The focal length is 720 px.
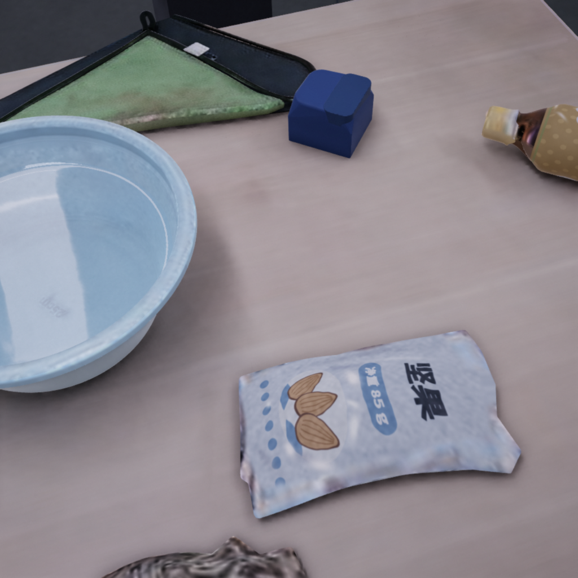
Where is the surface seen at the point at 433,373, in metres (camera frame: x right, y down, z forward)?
(0.108, 0.064, 0.543)

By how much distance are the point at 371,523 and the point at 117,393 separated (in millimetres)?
215

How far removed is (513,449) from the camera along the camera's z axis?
51.8 centimetres

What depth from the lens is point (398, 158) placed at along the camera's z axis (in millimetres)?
707

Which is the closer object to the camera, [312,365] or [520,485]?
[520,485]

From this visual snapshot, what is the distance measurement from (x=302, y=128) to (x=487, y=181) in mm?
184

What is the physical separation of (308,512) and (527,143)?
15.34 inches

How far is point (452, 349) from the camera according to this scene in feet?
1.856

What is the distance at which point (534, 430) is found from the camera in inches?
21.04

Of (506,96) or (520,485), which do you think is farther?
(506,96)

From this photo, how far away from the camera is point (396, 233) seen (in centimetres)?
65.1

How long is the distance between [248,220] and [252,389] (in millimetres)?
181

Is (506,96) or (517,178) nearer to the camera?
(517,178)

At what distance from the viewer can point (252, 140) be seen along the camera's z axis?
0.728 metres

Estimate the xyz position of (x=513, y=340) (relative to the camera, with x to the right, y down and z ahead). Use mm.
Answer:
(180, 41, 581)

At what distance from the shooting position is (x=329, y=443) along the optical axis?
510mm

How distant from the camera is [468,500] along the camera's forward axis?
505 mm

